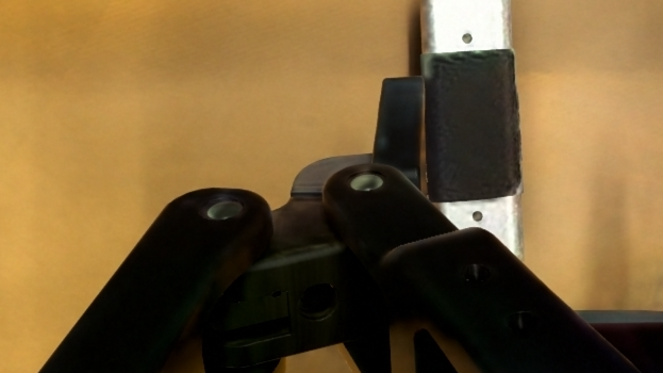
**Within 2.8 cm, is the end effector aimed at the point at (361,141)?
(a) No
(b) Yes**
a

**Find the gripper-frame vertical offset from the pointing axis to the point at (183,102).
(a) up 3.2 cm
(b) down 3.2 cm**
b

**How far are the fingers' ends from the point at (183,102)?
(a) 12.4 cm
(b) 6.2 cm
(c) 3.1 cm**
a

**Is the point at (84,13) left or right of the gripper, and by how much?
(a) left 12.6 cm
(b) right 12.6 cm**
a

